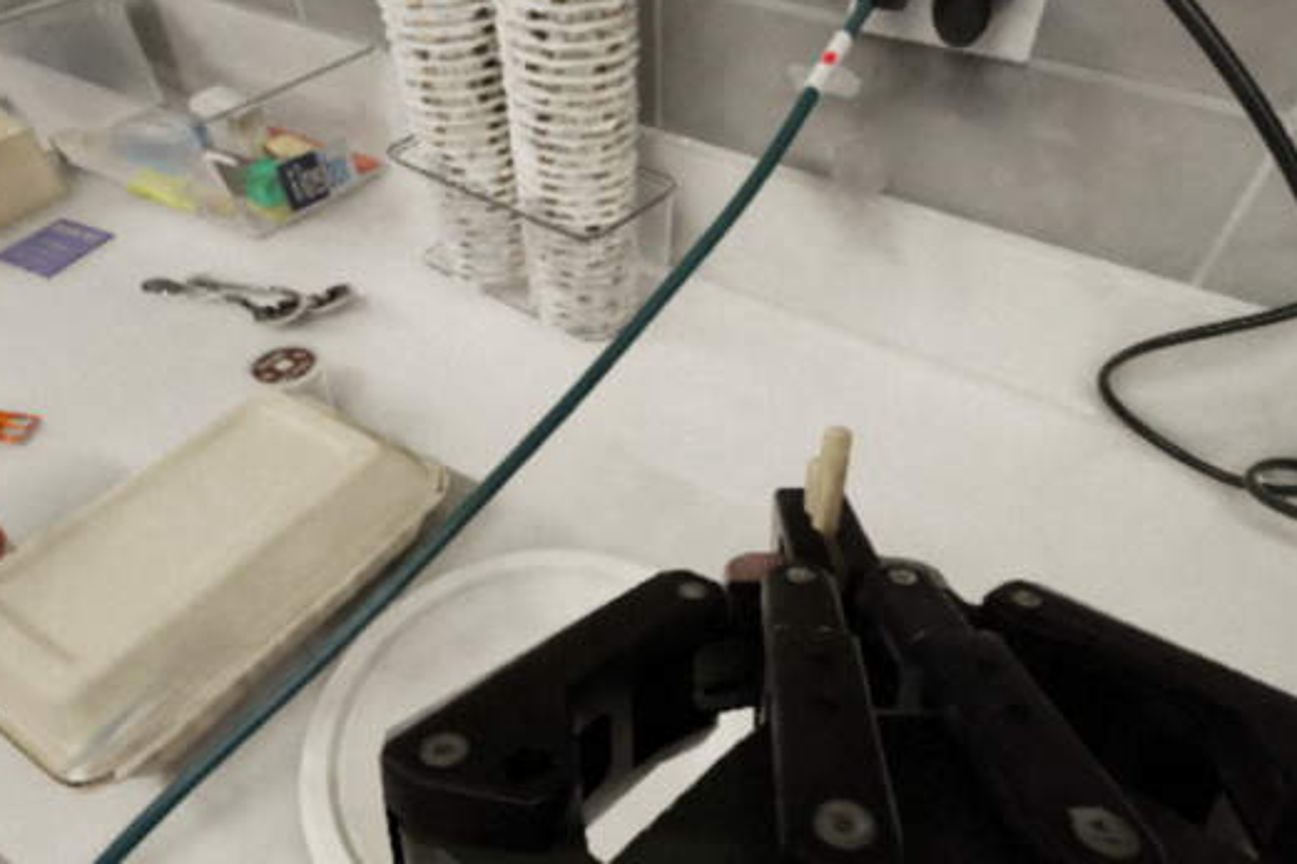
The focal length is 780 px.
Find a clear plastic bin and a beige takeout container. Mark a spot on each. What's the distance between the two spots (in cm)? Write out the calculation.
Clear plastic bin: pixel (100, 83), depth ≈ 79.7 cm
Beige takeout container: pixel (135, 663), depth ≈ 35.0 cm
Difference across the image ≈ 62.7 cm
Depth difference = 79.7 - 35.0 = 44.7 cm
Straight-line distance = sqrt(difference across the image^2 + depth difference^2) = sqrt(62.7^2 + 44.7^2) = 77.0 cm
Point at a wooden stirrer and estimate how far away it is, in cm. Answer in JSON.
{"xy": [822, 504], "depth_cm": 14.8}
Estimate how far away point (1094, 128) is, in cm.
46.8
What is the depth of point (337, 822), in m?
0.358
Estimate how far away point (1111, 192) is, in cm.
48.5
